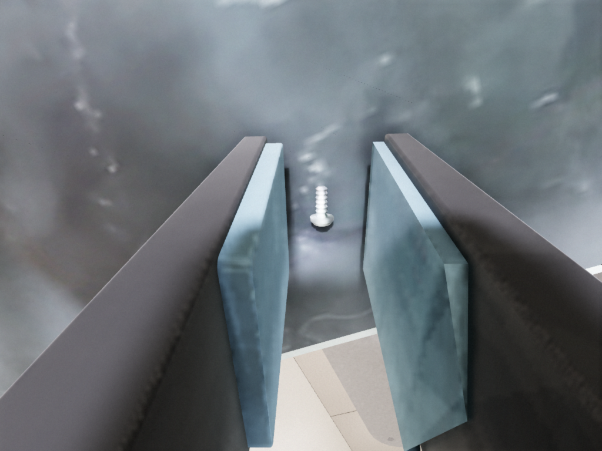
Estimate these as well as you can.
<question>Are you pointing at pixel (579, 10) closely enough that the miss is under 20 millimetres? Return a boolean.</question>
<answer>False</answer>
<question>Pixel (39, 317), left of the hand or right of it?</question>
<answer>I'm going with left.</answer>
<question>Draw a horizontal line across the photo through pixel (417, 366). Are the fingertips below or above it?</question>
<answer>The fingertips appear above pixel (417, 366) in the photo.</answer>
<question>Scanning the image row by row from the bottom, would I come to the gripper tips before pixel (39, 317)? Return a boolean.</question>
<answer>False.</answer>
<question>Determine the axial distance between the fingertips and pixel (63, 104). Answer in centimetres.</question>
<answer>Around 0.8 centimetres forward.</answer>
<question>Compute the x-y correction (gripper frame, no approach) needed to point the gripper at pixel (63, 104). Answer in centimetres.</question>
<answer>Move 5.2 centimetres left and 1.9 centimetres up.</answer>
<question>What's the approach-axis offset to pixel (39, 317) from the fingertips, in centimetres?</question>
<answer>Looks like 0.8 centimetres.</answer>
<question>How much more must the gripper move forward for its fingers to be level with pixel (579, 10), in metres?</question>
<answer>0.007 metres.</answer>
